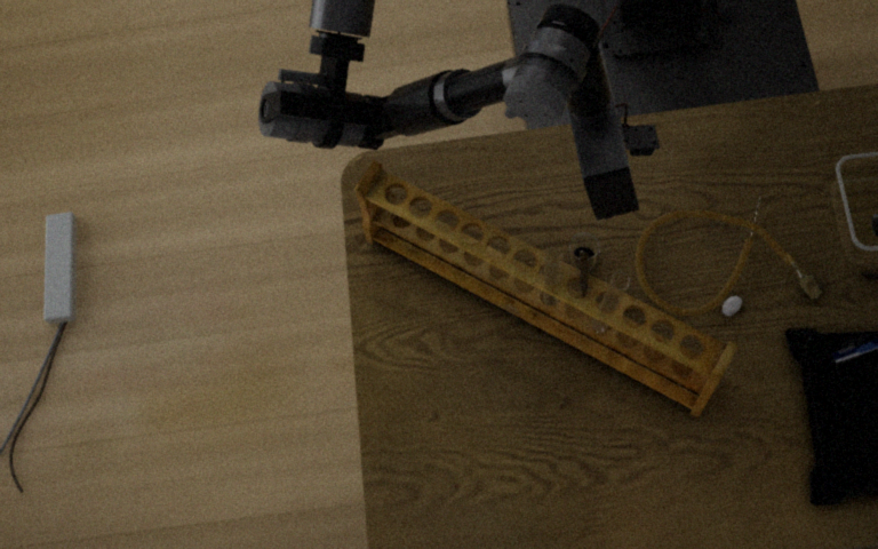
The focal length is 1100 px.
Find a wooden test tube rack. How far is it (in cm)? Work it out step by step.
Position in the image: (678, 367)
Opposite edges: (358, 199), (718, 381)
Size in pixels = √((718 − 358)² + (381 − 199)²) = 403 px
Physical size ≈ 49.0 cm
Depth = focal length × physical size / size in pixels = 1100 × 49.0 / 403 = 133.7 cm
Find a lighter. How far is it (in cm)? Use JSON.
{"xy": [852, 350], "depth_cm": 133.2}
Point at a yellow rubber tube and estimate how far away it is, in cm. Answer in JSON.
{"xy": [736, 272], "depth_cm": 140.1}
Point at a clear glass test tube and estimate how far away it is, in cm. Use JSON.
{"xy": [617, 288], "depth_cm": 121.3}
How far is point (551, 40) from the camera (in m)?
0.902
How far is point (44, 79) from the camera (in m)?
2.503
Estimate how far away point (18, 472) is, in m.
2.187
